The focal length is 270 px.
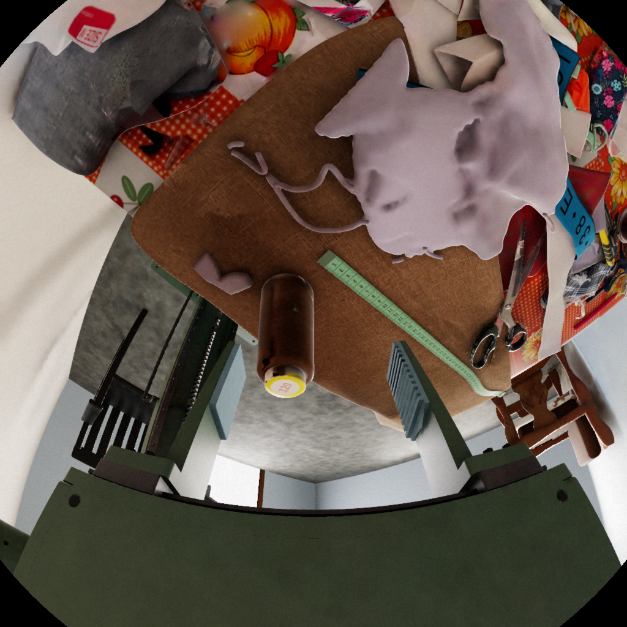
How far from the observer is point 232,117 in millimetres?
166

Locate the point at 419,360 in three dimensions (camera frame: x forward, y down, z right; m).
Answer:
(0.373, 0.069, 0.154)

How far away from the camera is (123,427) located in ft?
3.93

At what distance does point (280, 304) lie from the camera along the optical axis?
24.0cm

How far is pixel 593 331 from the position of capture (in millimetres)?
944

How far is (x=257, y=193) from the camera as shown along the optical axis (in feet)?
0.71

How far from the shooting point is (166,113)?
15.1 centimetres

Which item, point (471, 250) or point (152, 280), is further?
point (152, 280)

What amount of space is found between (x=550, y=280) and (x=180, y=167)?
0.42 m

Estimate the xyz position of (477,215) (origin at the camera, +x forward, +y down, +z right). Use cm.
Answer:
(19.6, -8.3, 14.0)

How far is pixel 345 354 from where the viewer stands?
0.36 meters

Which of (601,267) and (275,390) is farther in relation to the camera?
(601,267)

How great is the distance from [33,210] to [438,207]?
2.008 ft

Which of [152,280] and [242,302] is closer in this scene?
[242,302]

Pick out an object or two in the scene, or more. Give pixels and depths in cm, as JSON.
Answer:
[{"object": "black handled scissors", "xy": [520, 280], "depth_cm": 26.1}, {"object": "brown thread spool", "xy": [283, 300], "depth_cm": 24.3}, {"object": "green tape measure", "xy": [386, 305], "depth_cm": 30.2}]

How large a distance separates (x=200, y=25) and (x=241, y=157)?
4.74 inches

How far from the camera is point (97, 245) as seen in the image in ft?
2.66

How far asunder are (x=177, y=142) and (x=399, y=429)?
657 mm
